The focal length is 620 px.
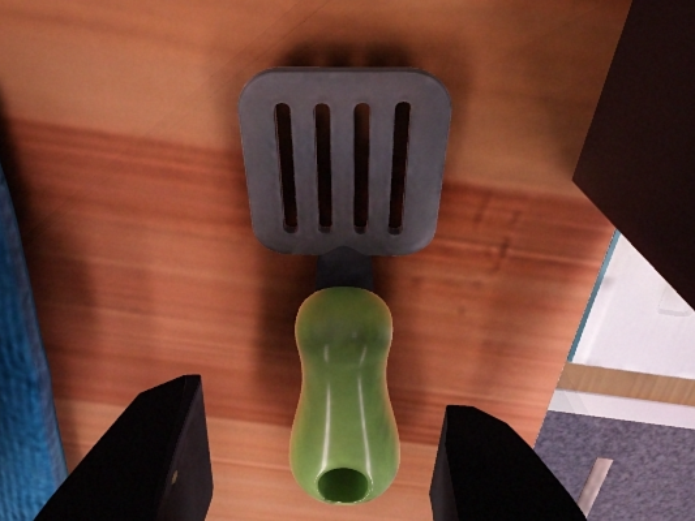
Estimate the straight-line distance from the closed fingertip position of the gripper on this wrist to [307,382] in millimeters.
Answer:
10

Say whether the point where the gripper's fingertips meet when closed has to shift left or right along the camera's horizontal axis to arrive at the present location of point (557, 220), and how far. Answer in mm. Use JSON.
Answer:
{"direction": "right", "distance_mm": 42}

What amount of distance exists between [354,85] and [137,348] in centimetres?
7.2

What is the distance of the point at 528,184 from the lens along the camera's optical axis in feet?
0.365

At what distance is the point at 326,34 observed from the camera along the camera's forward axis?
100 mm

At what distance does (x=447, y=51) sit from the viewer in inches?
3.98

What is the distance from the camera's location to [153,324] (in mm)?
125

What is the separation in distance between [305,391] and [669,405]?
230 millimetres

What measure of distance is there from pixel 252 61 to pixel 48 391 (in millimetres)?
79

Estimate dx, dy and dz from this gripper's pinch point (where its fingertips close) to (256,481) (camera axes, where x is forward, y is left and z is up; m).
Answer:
(0.032, 0.017, -0.019)

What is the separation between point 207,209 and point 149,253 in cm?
1.5

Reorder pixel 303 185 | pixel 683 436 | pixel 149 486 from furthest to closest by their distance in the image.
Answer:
pixel 683 436 > pixel 303 185 > pixel 149 486

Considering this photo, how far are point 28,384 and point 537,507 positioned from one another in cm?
9.8

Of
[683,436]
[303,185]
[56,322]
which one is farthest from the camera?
[683,436]

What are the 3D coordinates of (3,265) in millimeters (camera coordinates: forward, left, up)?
(111, 62, -1)

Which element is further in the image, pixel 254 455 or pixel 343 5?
pixel 254 455

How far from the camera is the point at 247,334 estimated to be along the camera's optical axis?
0.413 ft

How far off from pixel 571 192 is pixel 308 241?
0.048 m

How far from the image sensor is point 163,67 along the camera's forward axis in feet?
0.336

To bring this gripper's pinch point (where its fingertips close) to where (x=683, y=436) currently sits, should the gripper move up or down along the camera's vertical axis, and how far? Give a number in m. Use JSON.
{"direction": "down", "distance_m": 0.204}

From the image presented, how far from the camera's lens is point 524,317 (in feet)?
0.406

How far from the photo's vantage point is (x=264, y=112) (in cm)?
9.5

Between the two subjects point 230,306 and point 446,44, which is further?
point 230,306

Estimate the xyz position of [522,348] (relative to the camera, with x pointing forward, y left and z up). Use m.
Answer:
(0.127, -0.036, -0.018)

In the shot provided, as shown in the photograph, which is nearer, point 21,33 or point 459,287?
point 21,33

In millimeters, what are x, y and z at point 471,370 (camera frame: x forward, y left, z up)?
(130, -26, -23)

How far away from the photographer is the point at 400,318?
12.4 cm
